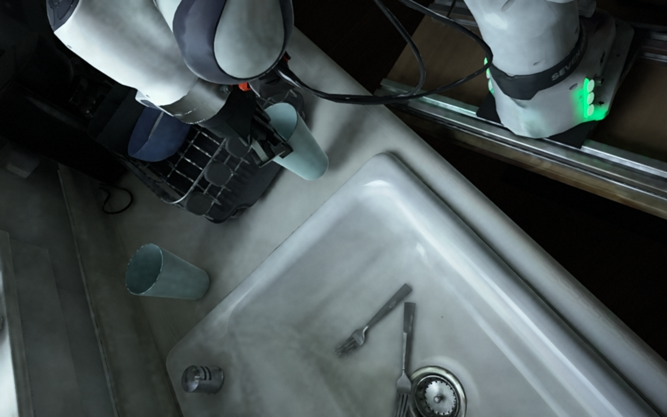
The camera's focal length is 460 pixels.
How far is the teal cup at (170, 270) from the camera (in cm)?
79.9
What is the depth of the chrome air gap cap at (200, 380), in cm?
73.4
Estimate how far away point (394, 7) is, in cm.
217.4
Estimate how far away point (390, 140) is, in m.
0.782
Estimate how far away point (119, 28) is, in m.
0.396
